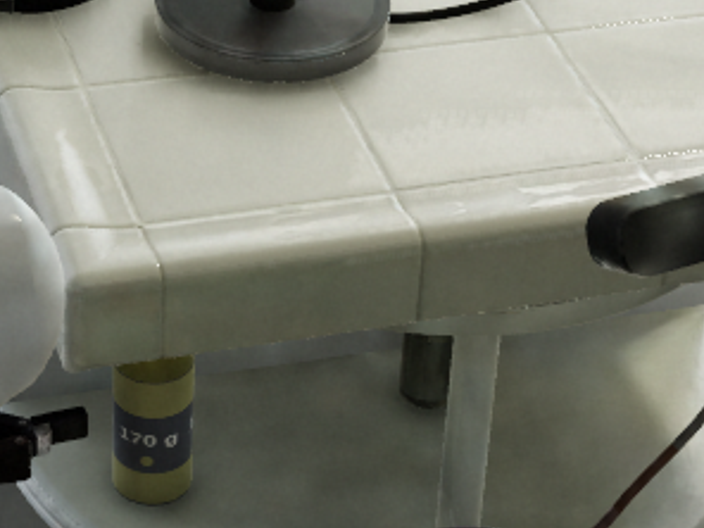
Prompt: is the yellow cylindrical container at <160, 419> behind the spot at pixel <196, 334> depth-wise
Response: Yes.

Prompt: is the spot at pixel <27, 179> behind the spot at pixel <629, 341> depth-wise
Response: No.

Prompt: What is the depth value of the black cord at <445, 15>? Roughly is fine.
Response: About 187 cm from the camera.

Prompt: Measure how far the black cord at <445, 15> and the spot at pixel <74, 445> are from each other. Roughly is fine.
Response: Estimated: 40 cm.

Prompt: Camera-to-spot at pixel <74, 445> range? Roughly is fine.
Response: It's about 200 cm away.

Prompt: What distance is the spot at pixel <44, 379> from the camera at? Roughly is fine.
Response: Around 203 cm.

Prompt: What's the distance from my viewpoint to the spot at pixel <360, 103>? Roughly is fine.
Response: 179 cm or so.

